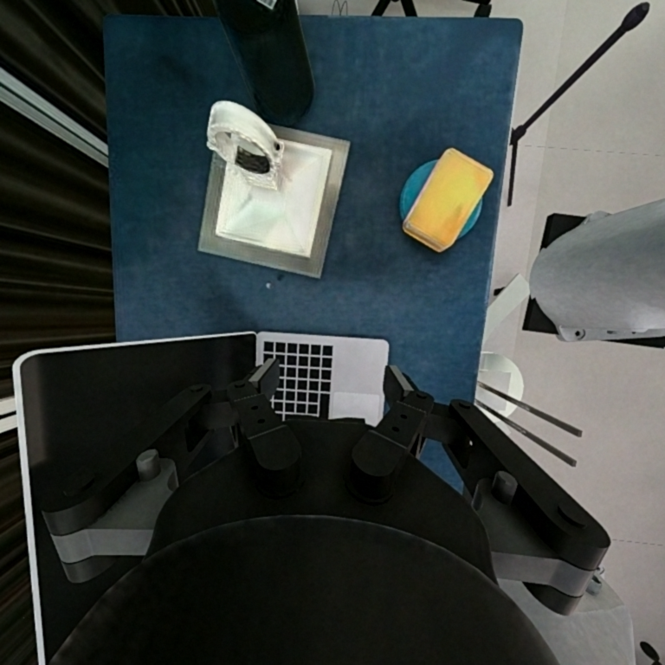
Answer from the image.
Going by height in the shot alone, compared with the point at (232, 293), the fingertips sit lower.
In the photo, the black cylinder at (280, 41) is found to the left of the gripper.
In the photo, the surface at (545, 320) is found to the right of the gripper.
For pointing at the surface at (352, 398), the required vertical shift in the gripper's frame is down.
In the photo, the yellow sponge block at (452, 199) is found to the right of the gripper.
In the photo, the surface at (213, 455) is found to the left of the gripper.
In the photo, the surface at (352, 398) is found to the right of the gripper.
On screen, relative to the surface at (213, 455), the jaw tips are higher.
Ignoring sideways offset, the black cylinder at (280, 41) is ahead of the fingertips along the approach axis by 14.6 cm.
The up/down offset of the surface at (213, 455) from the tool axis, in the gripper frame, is 14.9 cm down.
